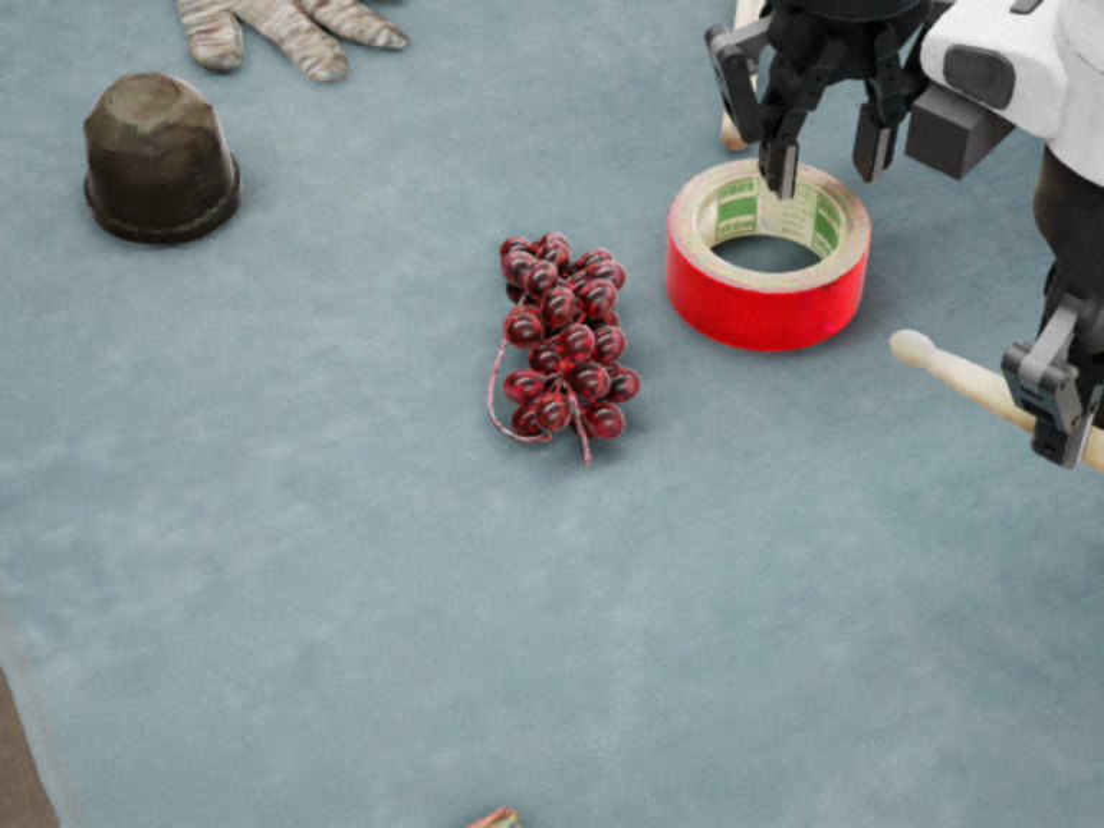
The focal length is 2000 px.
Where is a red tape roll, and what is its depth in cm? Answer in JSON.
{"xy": [739, 203], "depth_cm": 106.4}
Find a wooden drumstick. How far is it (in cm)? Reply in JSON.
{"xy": [917, 350], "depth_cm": 89.7}
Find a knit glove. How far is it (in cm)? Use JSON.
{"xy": [296, 26], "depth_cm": 119.2}
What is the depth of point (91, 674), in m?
0.886
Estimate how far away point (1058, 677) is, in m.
0.884
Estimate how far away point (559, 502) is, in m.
0.954
